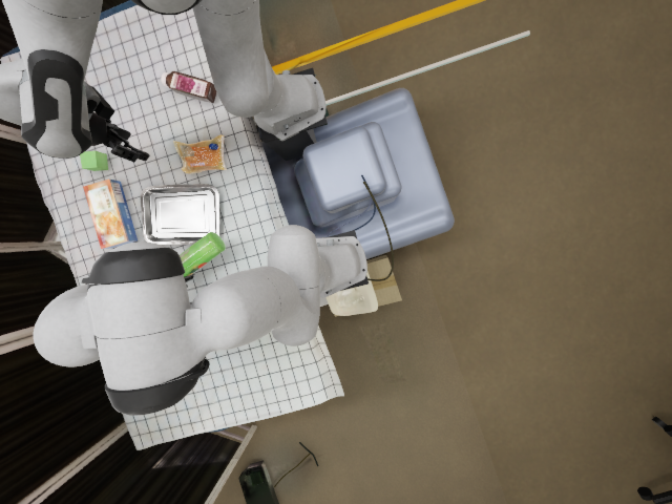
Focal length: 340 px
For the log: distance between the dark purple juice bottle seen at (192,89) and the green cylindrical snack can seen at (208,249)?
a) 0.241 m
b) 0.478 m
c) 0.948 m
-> b
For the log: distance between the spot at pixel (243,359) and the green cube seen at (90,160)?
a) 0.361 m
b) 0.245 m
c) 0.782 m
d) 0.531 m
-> c
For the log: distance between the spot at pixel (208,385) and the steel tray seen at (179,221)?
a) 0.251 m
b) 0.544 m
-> b
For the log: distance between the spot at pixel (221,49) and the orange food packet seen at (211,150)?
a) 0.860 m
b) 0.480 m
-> b
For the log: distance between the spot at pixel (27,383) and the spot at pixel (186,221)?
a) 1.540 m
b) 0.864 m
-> b
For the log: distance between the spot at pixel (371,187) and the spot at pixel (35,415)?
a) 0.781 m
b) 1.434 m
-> b
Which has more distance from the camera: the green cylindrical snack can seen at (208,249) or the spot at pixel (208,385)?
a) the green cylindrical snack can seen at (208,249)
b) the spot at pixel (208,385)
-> b
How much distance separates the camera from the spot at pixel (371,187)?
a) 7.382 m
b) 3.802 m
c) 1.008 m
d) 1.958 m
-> c
